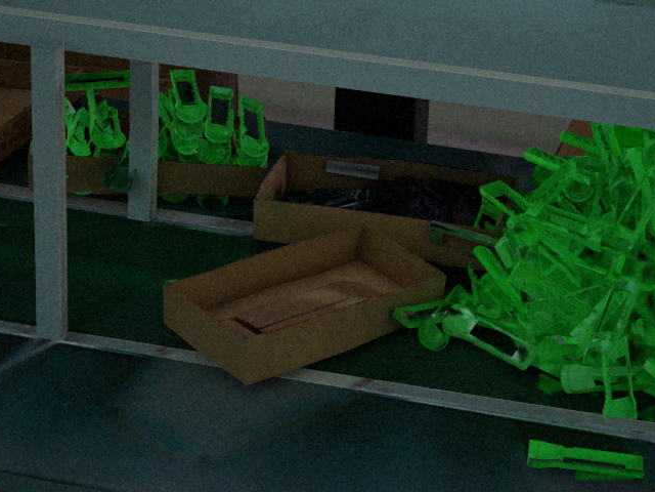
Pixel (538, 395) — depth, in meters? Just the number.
4.00

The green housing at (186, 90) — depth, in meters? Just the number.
4.54

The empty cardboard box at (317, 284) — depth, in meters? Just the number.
4.24

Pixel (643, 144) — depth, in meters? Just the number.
4.32

